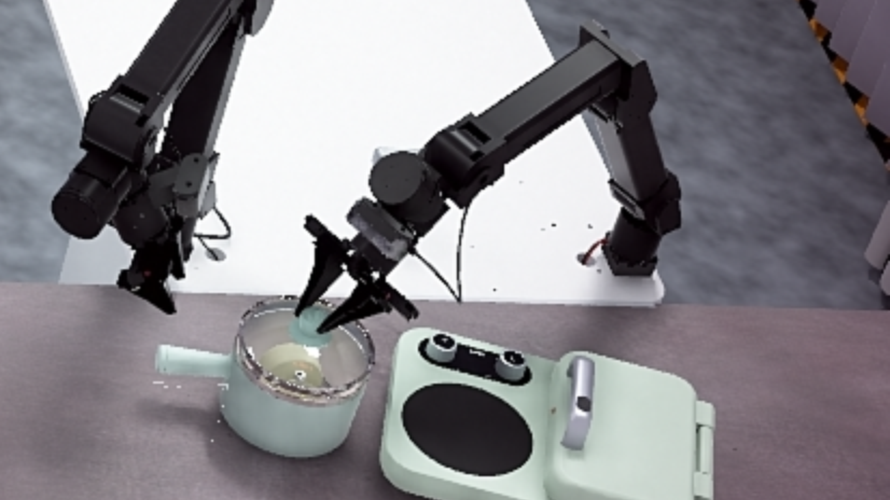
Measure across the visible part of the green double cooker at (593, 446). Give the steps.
Actual size ≈ 37.8 cm
Edges: (388, 393), (713, 478)
Apparent size = √((713 − 388)² + (478 − 393)²) = 336 px
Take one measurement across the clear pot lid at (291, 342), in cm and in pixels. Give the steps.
Actual size ≈ 15.8 cm
Edges: (237, 333), (374, 358)
Apparent size = √((374 − 237)² + (358 − 333)²) = 139 px
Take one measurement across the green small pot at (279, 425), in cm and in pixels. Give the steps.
Actual size ≈ 23.2 cm
Edges: (155, 364), (350, 424)
Apparent size = √((350 − 155)² + (424 − 364)²) = 204 px
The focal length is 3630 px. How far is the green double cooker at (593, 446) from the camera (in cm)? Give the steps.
Depth = focal length × actual size ÷ apparent size = 3630 × 37.8 ÷ 336 = 408.4 cm
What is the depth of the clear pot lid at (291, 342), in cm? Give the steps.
Depth = focal length × actual size ÷ apparent size = 3630 × 15.8 ÷ 139 = 412.6 cm
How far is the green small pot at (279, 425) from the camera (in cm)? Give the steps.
Depth = focal length × actual size ÷ apparent size = 3630 × 23.2 ÷ 204 = 412.8 cm
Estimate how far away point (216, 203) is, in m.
4.410
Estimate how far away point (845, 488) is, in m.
4.266
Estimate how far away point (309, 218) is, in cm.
407.2
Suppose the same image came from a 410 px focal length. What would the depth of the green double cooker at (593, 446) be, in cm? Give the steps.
Depth = focal length × actual size ÷ apparent size = 410 × 37.8 ÷ 336 = 46.1 cm
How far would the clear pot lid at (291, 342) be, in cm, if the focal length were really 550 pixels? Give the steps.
Depth = focal length × actual size ÷ apparent size = 550 × 15.8 ÷ 139 = 62.5 cm
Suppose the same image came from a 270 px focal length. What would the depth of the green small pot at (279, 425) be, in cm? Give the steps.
Depth = focal length × actual size ÷ apparent size = 270 × 23.2 ÷ 204 = 30.7 cm
